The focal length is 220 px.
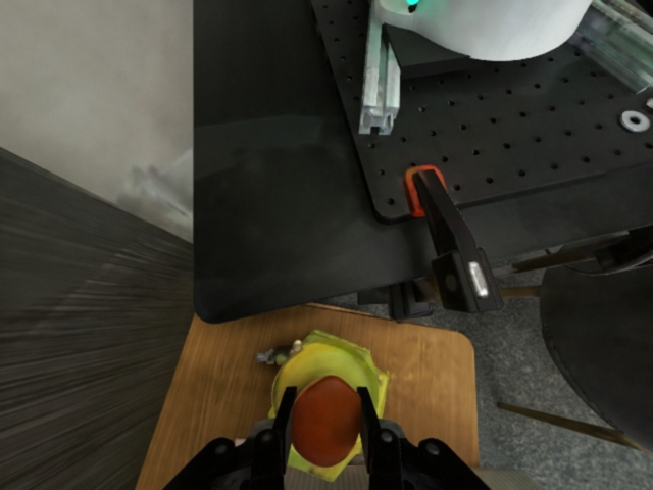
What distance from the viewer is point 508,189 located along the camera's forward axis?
16.1 cm

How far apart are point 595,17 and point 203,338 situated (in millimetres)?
464

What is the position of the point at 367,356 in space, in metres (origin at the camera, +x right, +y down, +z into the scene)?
(0.032, 0.087, 0.172)

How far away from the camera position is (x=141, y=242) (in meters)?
0.36

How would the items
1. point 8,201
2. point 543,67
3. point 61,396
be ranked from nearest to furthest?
point 543,67, point 8,201, point 61,396

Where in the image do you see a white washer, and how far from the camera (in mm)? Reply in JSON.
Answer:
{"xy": [643, 118], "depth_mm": 170}

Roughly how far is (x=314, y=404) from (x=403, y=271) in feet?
0.33

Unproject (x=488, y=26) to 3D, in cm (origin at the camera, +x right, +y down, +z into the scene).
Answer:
(11.1, -15.0, 15.1)

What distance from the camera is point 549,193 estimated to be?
17.2 centimetres

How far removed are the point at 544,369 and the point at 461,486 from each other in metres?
1.13

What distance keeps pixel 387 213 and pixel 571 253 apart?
290mm

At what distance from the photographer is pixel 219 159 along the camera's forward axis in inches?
7.59

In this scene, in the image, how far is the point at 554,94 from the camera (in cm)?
18.4

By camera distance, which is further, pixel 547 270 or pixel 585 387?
pixel 547 270

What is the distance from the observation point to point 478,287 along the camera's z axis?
0.363ft

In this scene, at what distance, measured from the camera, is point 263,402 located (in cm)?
22.5

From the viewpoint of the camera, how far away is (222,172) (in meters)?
0.19

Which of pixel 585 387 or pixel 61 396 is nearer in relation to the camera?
pixel 61 396
